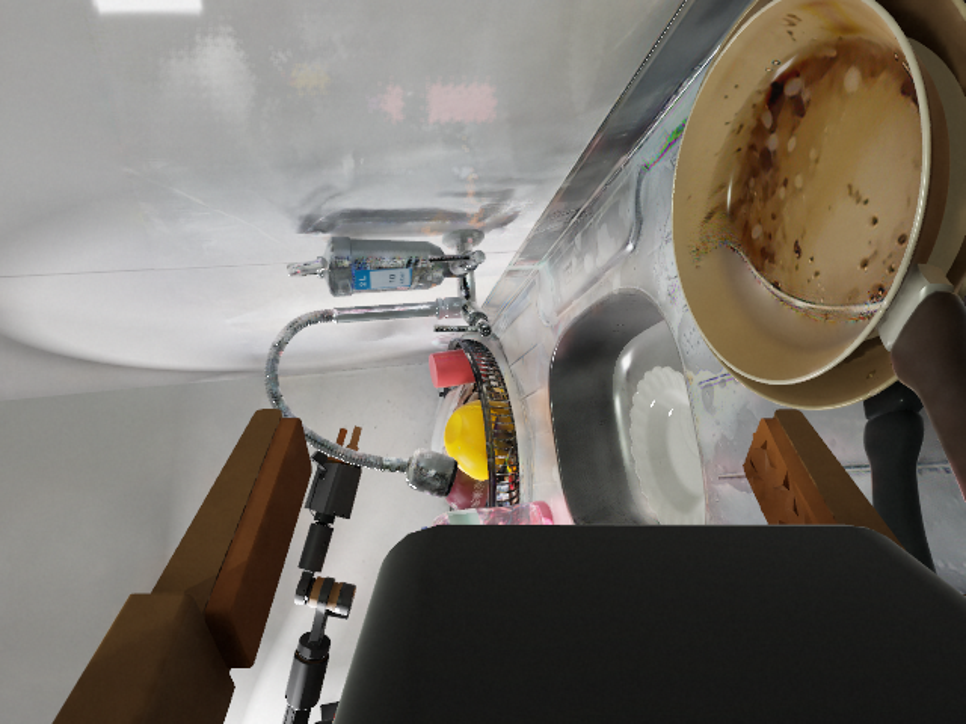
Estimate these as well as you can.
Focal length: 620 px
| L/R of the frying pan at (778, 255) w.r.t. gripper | Right. |
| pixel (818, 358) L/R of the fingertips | Right. |
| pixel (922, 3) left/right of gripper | Right. |
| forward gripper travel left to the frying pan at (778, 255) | 30.7 cm. |
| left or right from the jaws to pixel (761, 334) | Right. |
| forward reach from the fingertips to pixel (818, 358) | 21.8 cm. |
